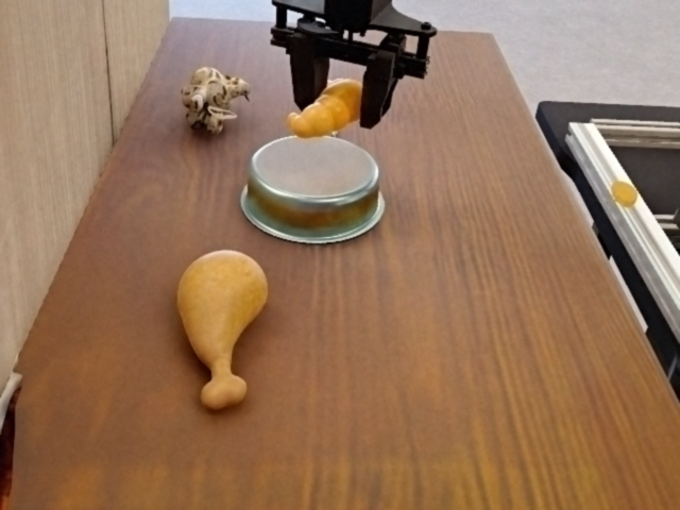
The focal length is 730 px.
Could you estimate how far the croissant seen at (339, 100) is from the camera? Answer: 17.5 inches
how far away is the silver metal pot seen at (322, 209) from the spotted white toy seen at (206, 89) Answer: 6.8 inches
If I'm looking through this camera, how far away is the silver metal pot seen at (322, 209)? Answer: 18.0 inches
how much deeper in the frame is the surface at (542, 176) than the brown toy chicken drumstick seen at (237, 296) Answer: 6.9 inches
